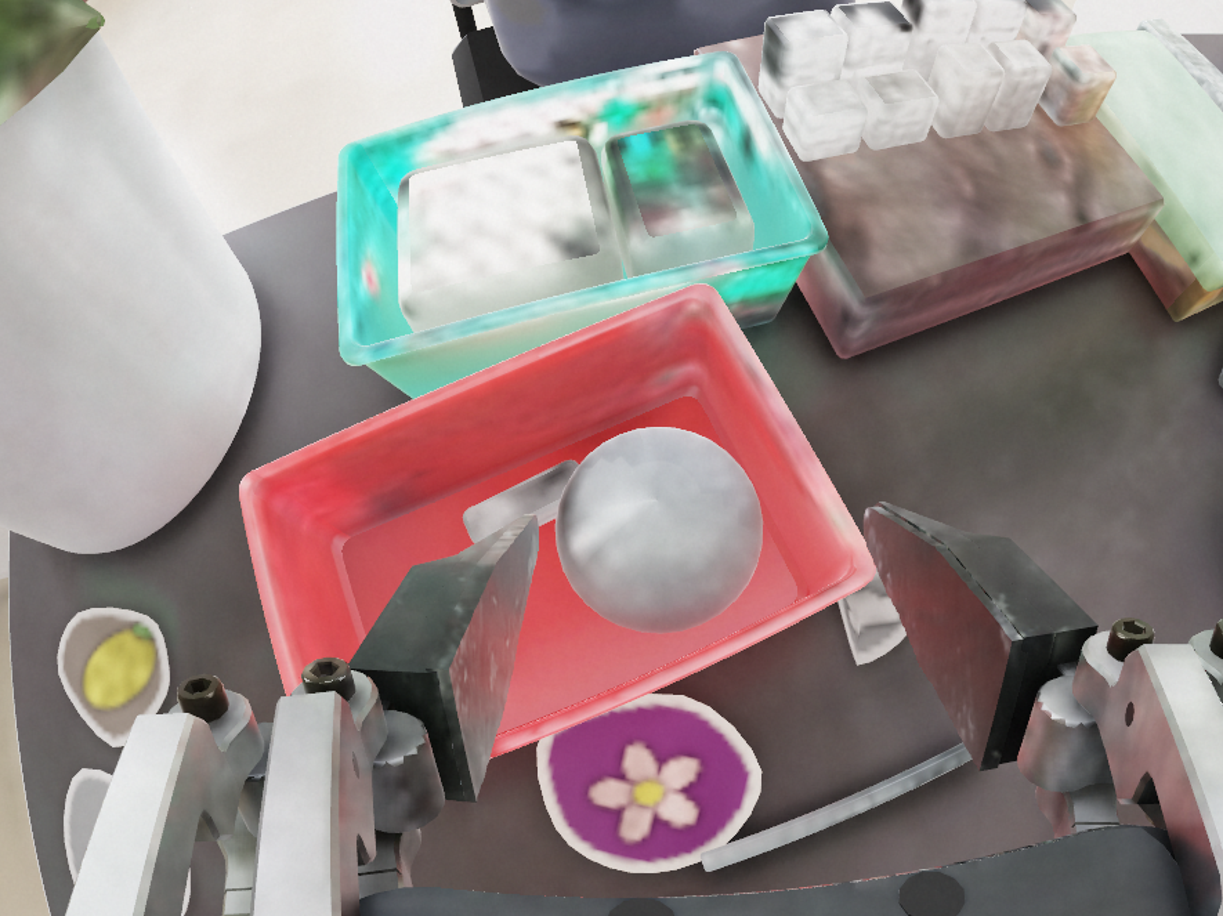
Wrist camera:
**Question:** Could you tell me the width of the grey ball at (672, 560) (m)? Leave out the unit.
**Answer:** 0.052

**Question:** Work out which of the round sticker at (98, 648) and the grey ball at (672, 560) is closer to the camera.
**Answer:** grey ball

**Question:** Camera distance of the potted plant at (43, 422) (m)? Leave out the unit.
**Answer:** 0.149

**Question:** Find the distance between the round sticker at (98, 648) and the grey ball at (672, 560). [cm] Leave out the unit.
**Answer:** 22.3

